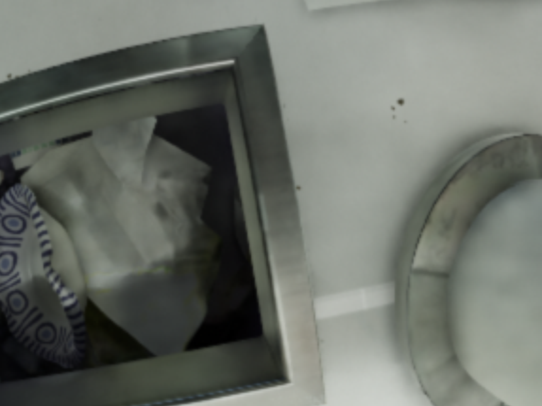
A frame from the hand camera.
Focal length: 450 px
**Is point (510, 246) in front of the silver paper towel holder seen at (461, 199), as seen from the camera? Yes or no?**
yes

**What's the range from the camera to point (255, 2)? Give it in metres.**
Its depth is about 0.206 m.

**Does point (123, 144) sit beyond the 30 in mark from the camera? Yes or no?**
no

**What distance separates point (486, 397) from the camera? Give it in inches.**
I'd estimate 8.2 in.

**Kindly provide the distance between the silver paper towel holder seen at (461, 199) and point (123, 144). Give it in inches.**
It's about 9.7 in.

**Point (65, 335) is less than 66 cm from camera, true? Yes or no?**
yes

